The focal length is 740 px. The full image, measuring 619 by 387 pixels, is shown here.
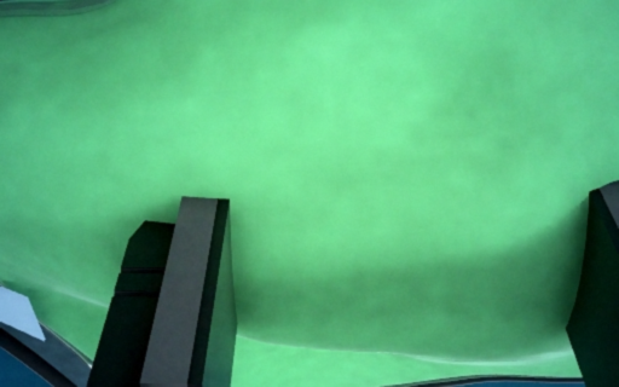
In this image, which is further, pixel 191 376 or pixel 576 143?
pixel 576 143

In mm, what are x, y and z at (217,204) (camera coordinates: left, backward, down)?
(12, -100, 2)

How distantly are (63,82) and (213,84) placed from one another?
2.2 centimetres

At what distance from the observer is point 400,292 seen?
10.6 cm

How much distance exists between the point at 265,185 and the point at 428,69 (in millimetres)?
27

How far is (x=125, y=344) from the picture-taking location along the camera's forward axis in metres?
0.087

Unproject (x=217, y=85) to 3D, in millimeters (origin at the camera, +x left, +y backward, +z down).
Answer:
(12, -99, -15)

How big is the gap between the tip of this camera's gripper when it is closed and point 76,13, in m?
0.060

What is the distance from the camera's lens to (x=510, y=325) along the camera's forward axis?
10.7 centimetres

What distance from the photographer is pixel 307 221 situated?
0.101 metres

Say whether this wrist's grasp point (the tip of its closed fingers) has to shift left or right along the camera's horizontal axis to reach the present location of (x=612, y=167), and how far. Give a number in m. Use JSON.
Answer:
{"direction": "right", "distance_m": 0.028}

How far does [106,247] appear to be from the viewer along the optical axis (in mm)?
107

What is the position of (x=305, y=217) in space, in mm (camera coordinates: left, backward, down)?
(1, -101, 3)

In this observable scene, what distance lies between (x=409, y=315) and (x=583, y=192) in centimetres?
3.0

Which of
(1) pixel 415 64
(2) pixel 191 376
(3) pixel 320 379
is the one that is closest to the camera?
(2) pixel 191 376

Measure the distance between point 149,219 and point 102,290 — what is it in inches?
0.73

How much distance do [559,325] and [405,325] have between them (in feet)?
0.075

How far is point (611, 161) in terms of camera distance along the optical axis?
0.103m

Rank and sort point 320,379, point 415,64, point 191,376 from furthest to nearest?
point 320,379, point 415,64, point 191,376

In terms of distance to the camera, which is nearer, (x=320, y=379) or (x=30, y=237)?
(x=30, y=237)

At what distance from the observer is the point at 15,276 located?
0.131 meters

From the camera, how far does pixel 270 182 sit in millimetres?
100

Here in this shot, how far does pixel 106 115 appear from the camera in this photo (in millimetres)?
101

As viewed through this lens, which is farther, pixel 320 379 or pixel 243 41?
pixel 320 379

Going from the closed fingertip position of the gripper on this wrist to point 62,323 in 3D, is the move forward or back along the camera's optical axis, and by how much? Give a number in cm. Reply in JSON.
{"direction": "forward", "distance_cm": 3.6}

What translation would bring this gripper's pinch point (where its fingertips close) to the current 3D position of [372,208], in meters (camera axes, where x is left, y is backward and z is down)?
(0.005, 0.010, -0.005)
